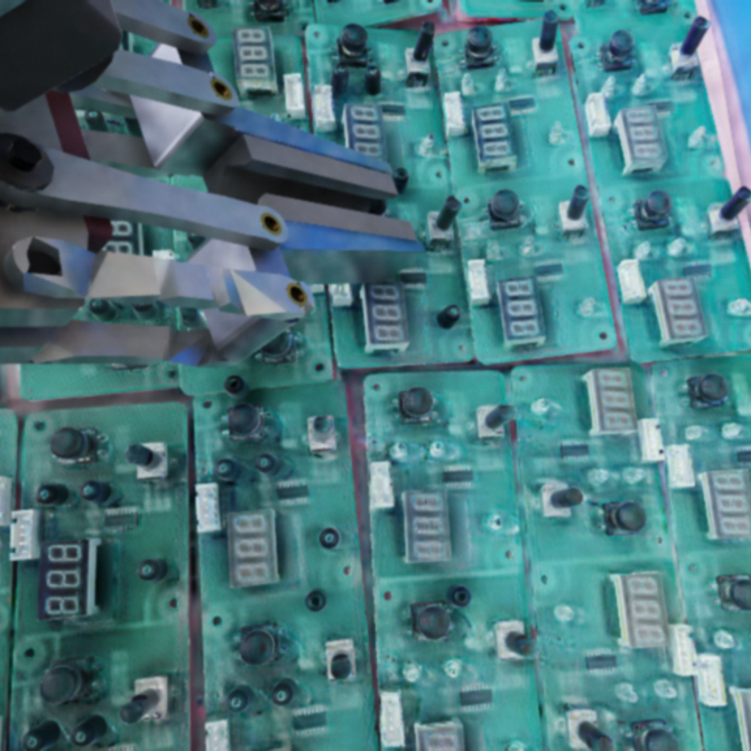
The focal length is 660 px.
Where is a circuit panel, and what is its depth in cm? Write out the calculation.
Position in the image: (526, 303)
Opposite edges: (490, 26), (548, 357)
Size in pixels = sqrt((548 - 490)**2 + (357 - 26)**2) = 336 px
Real size ~ 13.0 cm
Distance = focal length * real size / size in pixels = 660 * 13.0 / 336 = 25.5 cm
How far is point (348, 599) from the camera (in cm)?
21.4
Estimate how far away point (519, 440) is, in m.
0.234
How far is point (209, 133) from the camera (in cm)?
16.5
